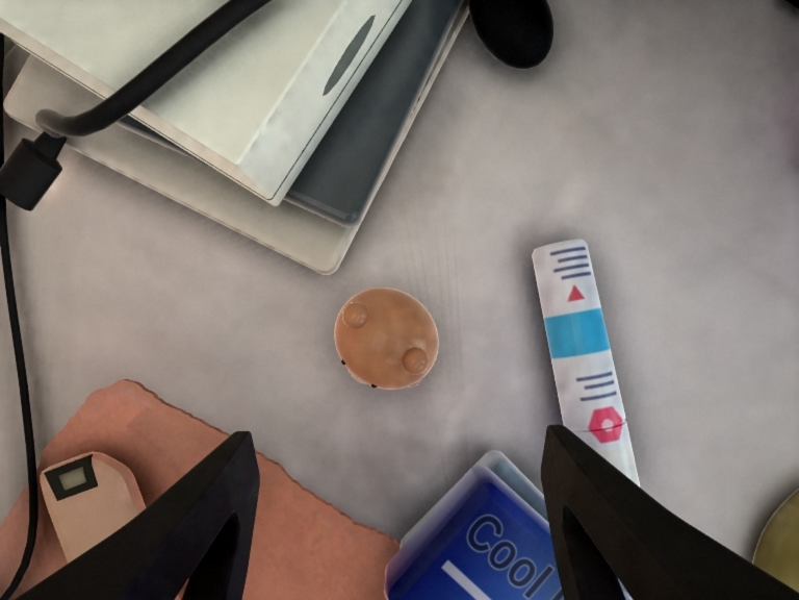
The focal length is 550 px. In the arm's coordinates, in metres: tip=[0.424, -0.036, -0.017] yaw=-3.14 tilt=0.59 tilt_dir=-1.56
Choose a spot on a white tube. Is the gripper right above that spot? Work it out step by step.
White tube: pixel (571, 272)
Going straight down, the gripper lands at: (400, 414)
Error right in the image: about 0.047 m
Error up in the image: about 0.039 m
Image right, in the arm's axes = (cos(yaw), sin(yaw)) = (cos(-3.14), sin(-3.14)) = (-1.000, -0.002)
Image up, in the arm's axes = (-sin(yaw), cos(yaw)) = (0.002, -1.000)
Move = error right * image right + error up * image up = 0.047 * (-1.000, -0.002) + 0.039 * (0.002, -1.000) = (-0.047, -0.039) m
Goal = tip + move = (0.424, -0.036) + (-0.047, -0.039) = (0.377, -0.075) m
Distance to move = sqrt((-0.047)^2 + (-0.039)^2) = 0.061 m
Lined up (within 0.02 m)? 0.061 >= 0.02, so no
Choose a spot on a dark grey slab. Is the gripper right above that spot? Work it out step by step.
Dark grey slab: pixel (391, 102)
Going straight down, the gripper lands at: (400, 414)
Error right in the image: about -0.001 m
Error up in the image: about 0.087 m
Image right, in the arm's axes = (cos(yaw), sin(yaw)) = (cos(-3.14), sin(-3.14)) = (-1.000, -0.002)
Image up, in the arm's axes = (-sin(yaw), cos(yaw)) = (0.002, -1.000)
Move = error right * image right + error up * image up = -0.001 * (-1.000, -0.002) + 0.087 * (0.002, -1.000) = (0.001, -0.087) m
Goal = tip + move = (0.424, -0.036) + (0.001, -0.087) = (0.425, -0.123) m
Distance to move = sqrt(0.001^2 + (-0.087)^2) = 0.087 m
Lined up (within 0.02 m)? 0.087 >= 0.02, so no
